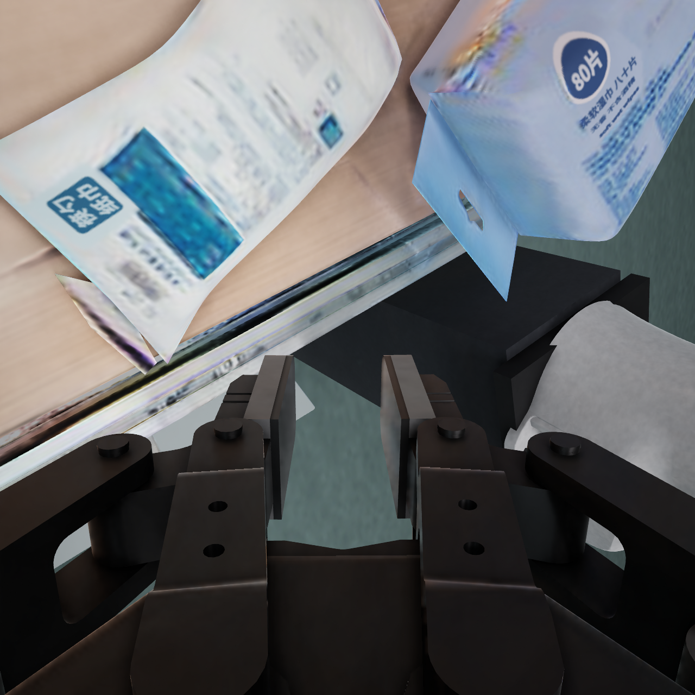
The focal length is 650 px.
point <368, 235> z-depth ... 14.2 inches
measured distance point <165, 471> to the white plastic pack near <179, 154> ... 6.6 inches
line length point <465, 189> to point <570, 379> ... 7.9 inches
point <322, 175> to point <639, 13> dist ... 6.1 inches
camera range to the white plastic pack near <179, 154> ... 9.7 inches
